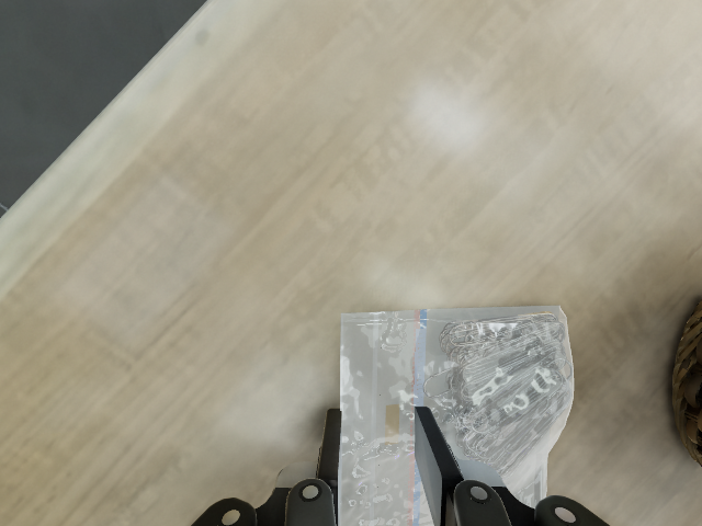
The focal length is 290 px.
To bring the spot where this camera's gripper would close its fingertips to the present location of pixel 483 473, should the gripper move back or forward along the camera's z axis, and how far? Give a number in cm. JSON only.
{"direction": "back", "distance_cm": 3.4}

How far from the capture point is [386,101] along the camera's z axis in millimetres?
113

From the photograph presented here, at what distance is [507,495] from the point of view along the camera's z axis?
0.081 metres

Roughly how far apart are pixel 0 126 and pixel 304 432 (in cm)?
146.6

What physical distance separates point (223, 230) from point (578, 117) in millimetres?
152

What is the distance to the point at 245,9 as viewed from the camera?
0.343 ft

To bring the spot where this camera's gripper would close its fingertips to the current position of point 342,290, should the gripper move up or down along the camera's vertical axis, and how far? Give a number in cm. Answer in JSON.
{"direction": "up", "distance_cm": 5.8}

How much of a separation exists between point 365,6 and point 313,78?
0.108 feet

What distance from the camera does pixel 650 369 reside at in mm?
140

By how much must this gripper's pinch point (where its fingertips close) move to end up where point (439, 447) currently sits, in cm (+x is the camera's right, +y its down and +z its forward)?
(1.7, -0.9, -2.7)

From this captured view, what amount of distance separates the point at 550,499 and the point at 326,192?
114 mm

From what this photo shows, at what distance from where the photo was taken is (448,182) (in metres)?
0.120

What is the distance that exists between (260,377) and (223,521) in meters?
0.053

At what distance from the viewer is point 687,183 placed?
5.18 inches

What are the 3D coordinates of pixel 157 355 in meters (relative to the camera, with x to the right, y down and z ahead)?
(-0.076, 0.036, 0.114)

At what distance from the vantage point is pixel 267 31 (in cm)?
10.6

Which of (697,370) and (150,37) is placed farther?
(150,37)

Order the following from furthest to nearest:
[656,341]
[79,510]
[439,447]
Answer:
1. [656,341]
2. [79,510]
3. [439,447]

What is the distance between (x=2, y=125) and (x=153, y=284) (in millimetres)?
1407

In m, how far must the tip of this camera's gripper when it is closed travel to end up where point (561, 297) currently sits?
0.099

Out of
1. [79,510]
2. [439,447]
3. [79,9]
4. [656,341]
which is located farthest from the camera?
[79,9]

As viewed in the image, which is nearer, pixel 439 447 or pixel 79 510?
pixel 439 447

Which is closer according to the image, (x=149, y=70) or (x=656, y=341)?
(x=149, y=70)

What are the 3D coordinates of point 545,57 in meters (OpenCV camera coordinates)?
(0.079, -0.083, 0.118)

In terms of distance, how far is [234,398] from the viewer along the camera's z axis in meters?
0.120

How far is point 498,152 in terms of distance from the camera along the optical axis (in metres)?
0.120

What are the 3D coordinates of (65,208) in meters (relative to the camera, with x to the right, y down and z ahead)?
(-0.103, -0.019, 0.105)
